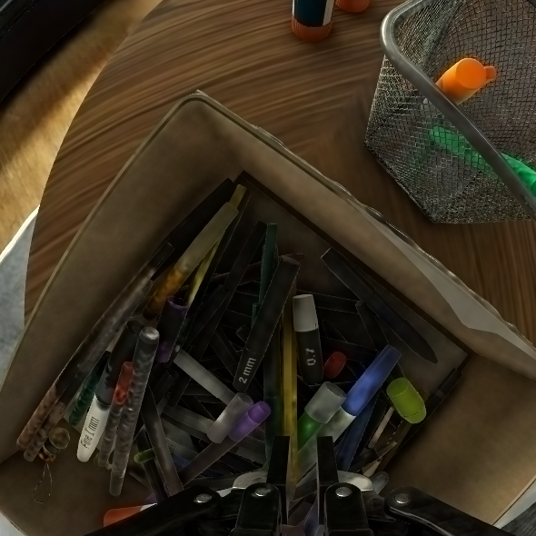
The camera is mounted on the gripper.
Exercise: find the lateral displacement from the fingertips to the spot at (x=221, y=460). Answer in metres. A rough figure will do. I'd say 0.05 m left.
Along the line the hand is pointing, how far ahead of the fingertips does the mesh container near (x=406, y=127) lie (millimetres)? Close to 69 mm.
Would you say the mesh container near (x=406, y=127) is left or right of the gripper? Pretty sure it's right.
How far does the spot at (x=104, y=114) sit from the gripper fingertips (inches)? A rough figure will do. I'd put it at 9 in.
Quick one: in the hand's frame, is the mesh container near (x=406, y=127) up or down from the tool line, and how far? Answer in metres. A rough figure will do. It's 0.17 m up in the gripper's frame.
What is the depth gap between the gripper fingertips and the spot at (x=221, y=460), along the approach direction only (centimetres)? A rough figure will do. About 4 cm along the axis.
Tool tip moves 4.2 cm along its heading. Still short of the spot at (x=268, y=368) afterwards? Nope.
